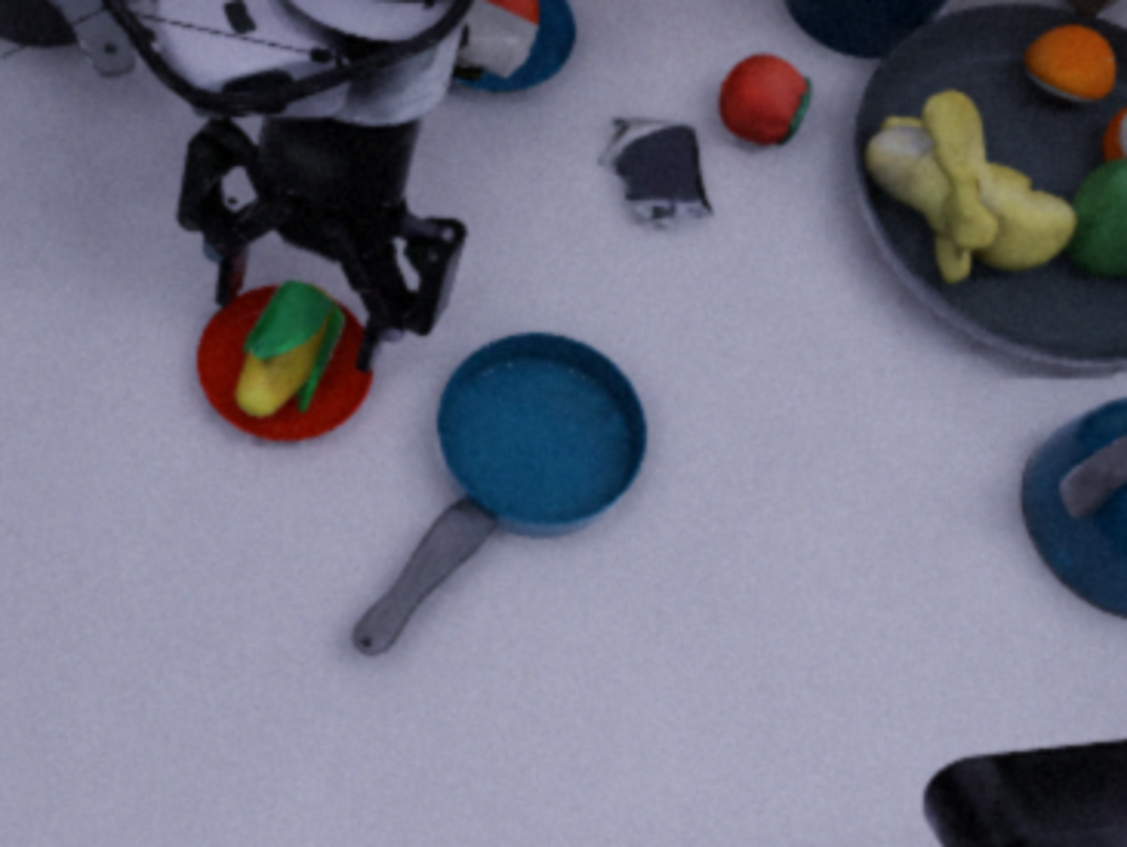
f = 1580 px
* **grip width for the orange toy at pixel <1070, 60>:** 51 mm.
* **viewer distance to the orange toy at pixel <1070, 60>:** 958 mm.
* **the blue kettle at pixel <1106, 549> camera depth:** 831 mm.
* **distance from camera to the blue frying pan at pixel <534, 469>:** 864 mm.
